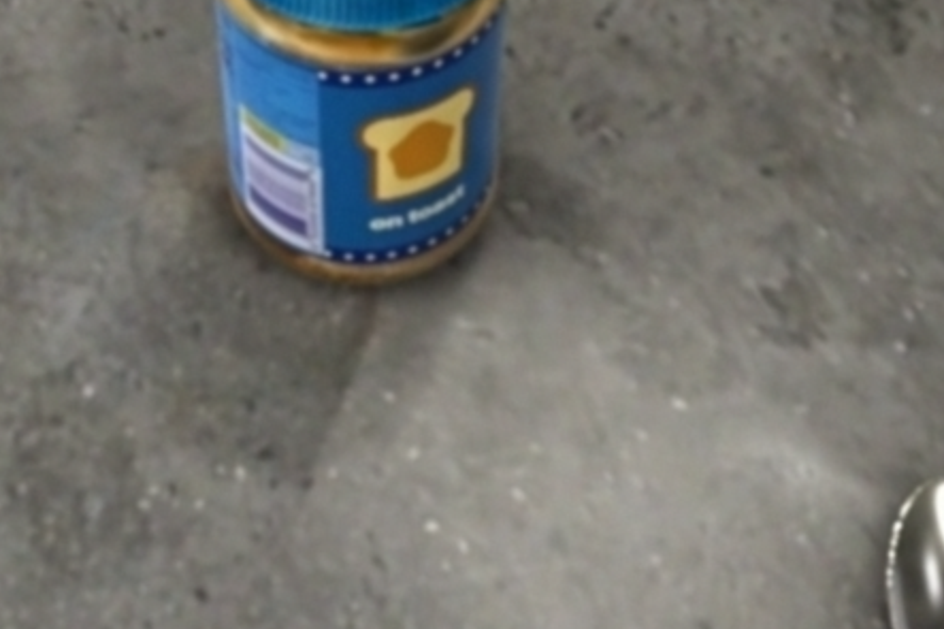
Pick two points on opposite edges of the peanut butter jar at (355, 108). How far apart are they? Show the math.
True size ≈ 7.0 cm
Edge pixels: (226, 106), (498, 112)
Size in pixels = √((498 − 226)² + (112 − 106)²) = 272 px
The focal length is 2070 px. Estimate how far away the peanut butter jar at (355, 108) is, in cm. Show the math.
Depth = focal length × true size / size in pixels = 2070 × 7.0 / 272 = 53.3 cm
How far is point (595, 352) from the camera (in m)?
0.547
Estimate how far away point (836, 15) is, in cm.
62.1
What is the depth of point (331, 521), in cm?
51.7
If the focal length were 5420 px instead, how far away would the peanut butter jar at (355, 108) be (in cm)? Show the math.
Depth = focal length × true size / size in pixels = 5420 × 7.0 / 272 = 139.5 cm
